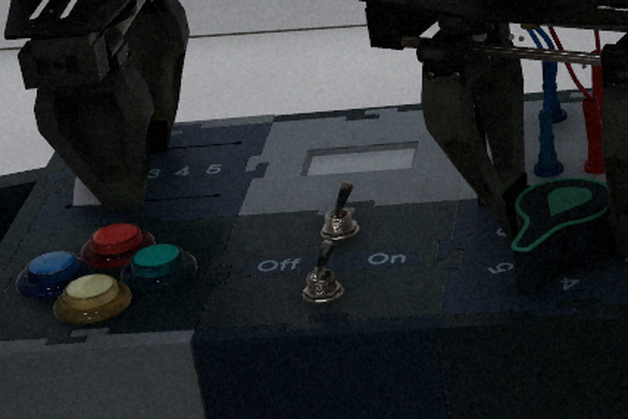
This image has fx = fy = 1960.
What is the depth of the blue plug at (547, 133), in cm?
87.9
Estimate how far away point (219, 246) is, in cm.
86.2
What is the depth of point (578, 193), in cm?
80.3
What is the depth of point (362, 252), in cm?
83.5
